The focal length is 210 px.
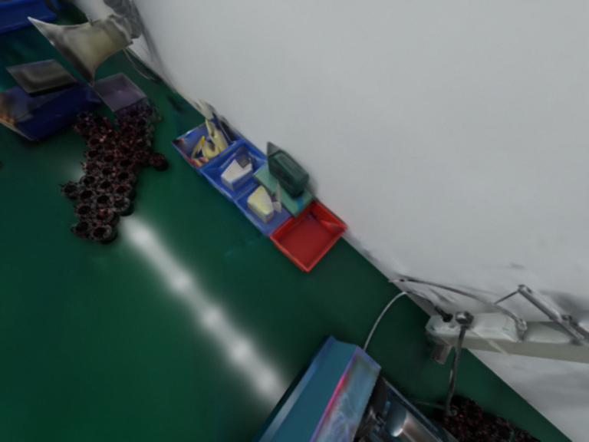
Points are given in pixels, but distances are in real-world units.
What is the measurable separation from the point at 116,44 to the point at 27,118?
0.339 meters

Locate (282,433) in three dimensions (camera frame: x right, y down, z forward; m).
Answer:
(-0.021, 0.369, 0.361)

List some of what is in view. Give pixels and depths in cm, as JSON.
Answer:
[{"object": "suction hood", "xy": [87, 54], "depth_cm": 61.4}, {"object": "blue box", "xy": [51, 94], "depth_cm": 63.7}, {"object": "purple tray", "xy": [123, 88], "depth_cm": 79.9}, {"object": "stator", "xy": [97, 201], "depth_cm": 56.3}]

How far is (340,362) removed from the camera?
36.9cm

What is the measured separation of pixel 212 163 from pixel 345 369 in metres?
0.602

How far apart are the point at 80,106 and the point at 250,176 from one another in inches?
24.31

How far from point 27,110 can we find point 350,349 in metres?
1.052

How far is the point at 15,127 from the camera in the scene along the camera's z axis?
1.944 ft

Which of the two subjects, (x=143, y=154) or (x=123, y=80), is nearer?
(x=143, y=154)

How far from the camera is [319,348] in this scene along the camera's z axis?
0.471 meters

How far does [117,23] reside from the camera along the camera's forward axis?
0.630 m

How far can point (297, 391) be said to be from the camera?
0.420 m

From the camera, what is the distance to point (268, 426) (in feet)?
1.290

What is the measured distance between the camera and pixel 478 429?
0.451 m

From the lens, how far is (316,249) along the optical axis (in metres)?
0.614

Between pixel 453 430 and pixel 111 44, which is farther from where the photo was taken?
pixel 111 44

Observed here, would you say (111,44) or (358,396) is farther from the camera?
(111,44)

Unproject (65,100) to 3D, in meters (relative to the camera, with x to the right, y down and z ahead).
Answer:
(-0.722, -0.381, 0.656)
